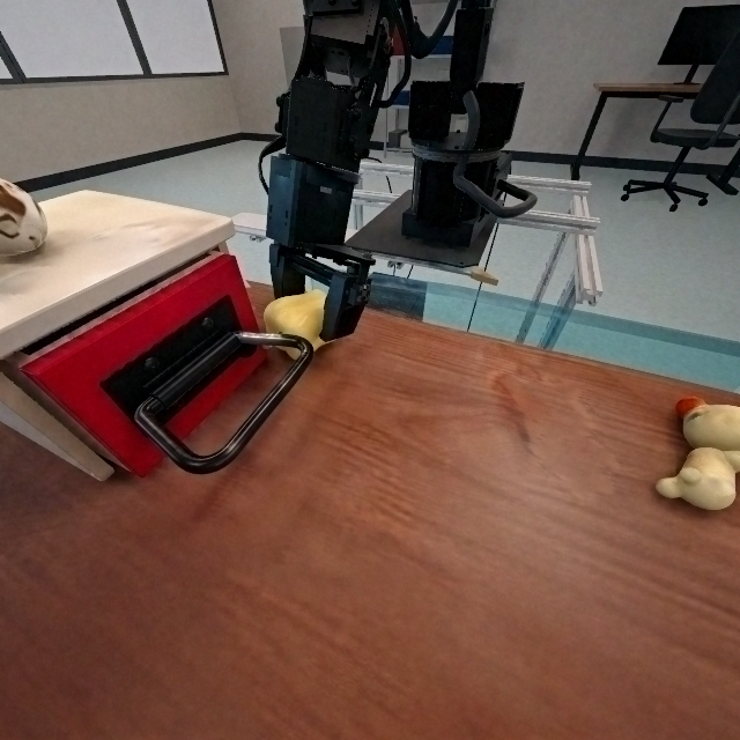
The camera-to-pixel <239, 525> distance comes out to 16.3 centimetres.
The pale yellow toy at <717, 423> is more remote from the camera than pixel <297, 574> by 3.0 centimetres.
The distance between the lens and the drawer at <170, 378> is 17.2 centimetres.
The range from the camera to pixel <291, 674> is 12.3 centimetres.
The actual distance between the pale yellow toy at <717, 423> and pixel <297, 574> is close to 24.1 centimetres.
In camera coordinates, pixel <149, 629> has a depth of 13.3 centimetres.
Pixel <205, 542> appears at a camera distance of 15.7 centimetres.
